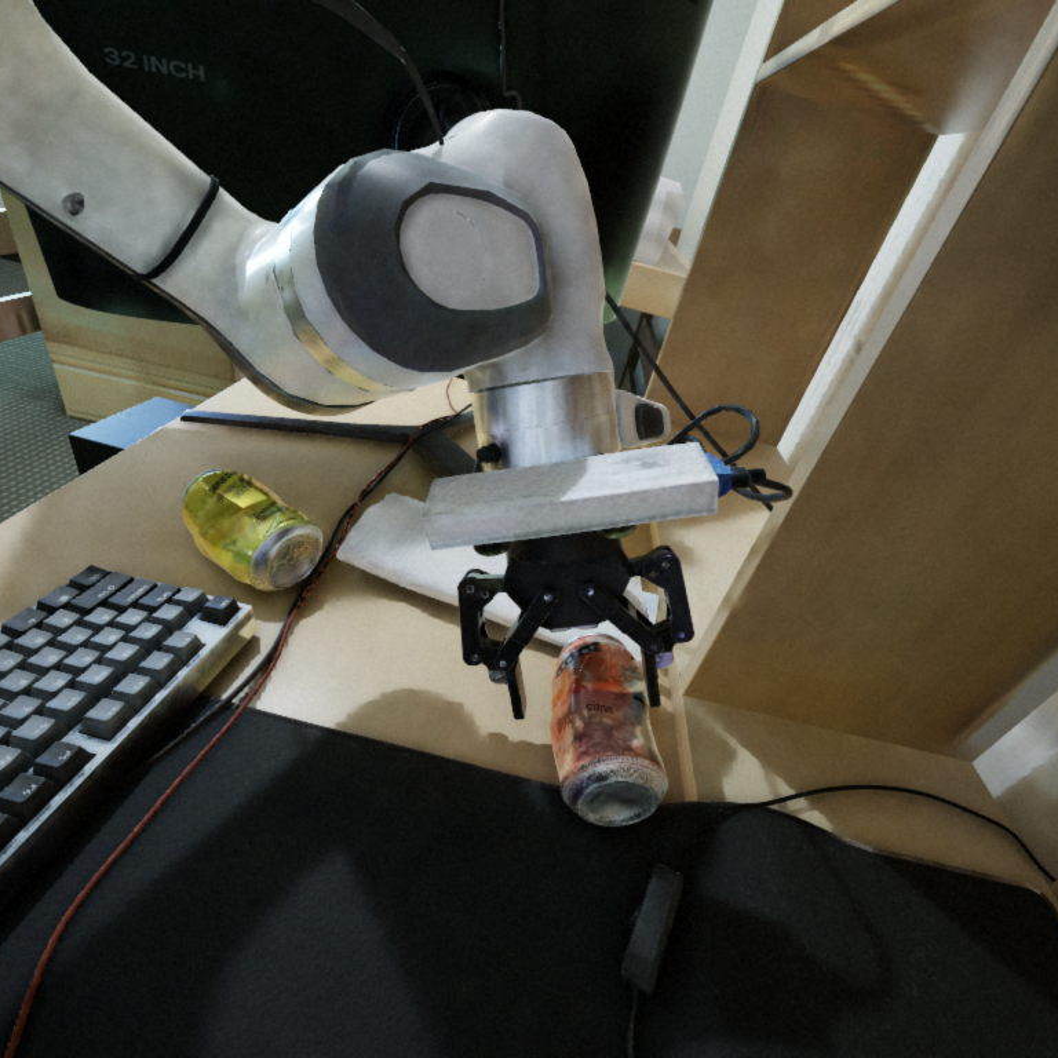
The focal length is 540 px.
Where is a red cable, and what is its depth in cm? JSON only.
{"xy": [156, 807], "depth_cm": 30.0}
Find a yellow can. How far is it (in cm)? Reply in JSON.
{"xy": [263, 559], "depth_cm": 42.2}
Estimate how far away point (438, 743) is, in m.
0.374
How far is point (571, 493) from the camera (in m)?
0.241
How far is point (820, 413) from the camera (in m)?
0.887
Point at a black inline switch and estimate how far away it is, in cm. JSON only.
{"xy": [652, 945], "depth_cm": 27.7}
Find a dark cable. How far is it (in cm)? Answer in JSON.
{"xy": [188, 732], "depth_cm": 33.7}
